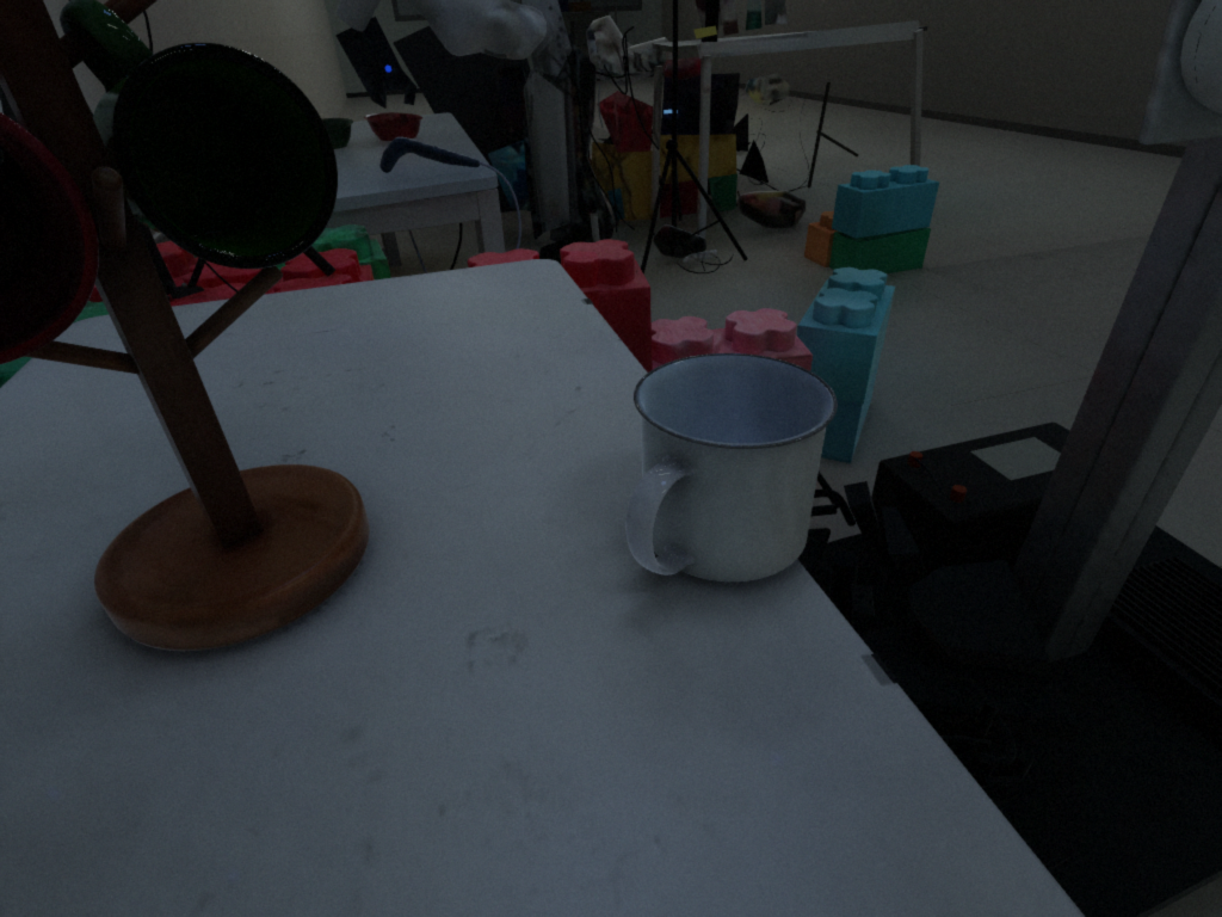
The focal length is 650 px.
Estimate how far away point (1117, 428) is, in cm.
66.0
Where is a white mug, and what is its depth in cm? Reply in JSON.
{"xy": [702, 518], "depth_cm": 35.2}
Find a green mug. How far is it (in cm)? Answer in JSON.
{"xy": [195, 115], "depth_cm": 33.7}
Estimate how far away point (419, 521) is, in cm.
43.6
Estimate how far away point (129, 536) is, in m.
0.395
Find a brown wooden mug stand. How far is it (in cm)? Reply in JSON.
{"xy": [168, 579], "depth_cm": 36.2}
